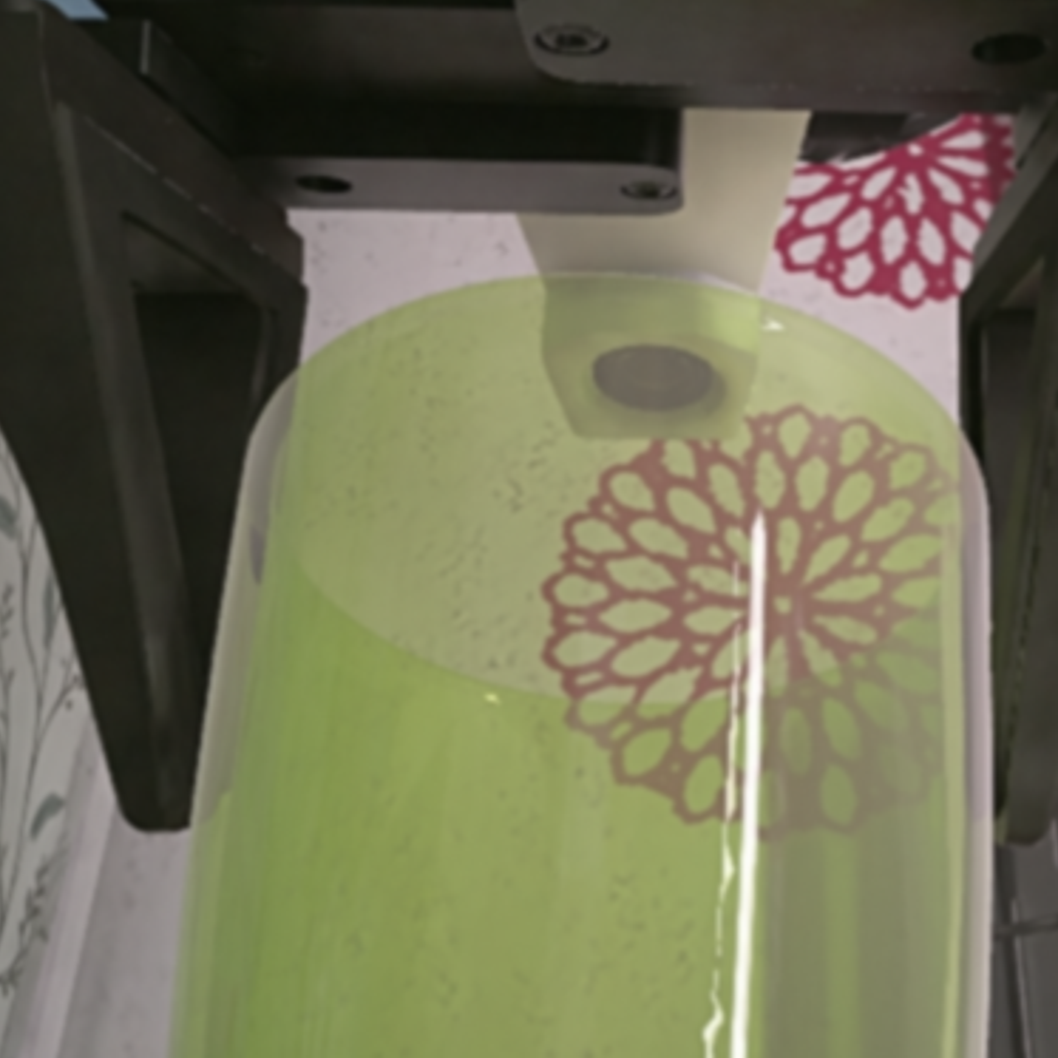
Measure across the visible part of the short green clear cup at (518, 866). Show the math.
Real span ≈ 6.7 cm
Opposite edges: (187, 852), (992, 887)
Apparent span = √((992 − 187)² + (887 − 852)²) = 806 px
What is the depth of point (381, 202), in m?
0.181
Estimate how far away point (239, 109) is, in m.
0.163
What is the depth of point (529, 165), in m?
0.165
